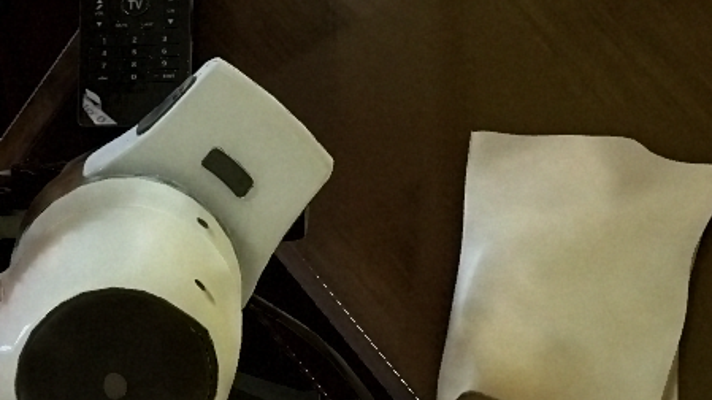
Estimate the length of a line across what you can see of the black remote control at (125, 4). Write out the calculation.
Actual size ≈ 5.4 cm
Edge pixels: (79, 4), (193, 6)
Size in pixels = √((193 − 79)² + (6 − 4)²) = 114 px
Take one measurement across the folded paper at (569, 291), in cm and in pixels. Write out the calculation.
Actual size ≈ 10.4 cm
Edge pixels: (458, 269), (684, 314)
Size in pixels = √((684 − 458)² + (314 − 269)²) = 230 px
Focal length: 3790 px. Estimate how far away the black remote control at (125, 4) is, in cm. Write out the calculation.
Distance = focal length × actual size ÷ size in pixels = 3790 × 5.4 ÷ 114 = 179.5 cm
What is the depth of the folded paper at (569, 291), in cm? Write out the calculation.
Distance = focal length × actual size ÷ size in pixels = 3790 × 10.4 ÷ 230 = 171.4 cm
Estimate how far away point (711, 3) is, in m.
1.812
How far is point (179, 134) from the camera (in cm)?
144.0
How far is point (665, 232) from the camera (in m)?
1.730
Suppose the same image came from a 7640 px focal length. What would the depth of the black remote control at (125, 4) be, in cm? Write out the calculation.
Distance = focal length × actual size ÷ size in pixels = 7640 × 5.4 ÷ 114 = 361.9 cm
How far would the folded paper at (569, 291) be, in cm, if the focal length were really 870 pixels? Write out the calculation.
Distance = focal length × actual size ÷ size in pixels = 870 × 10.4 ÷ 230 = 39.3 cm
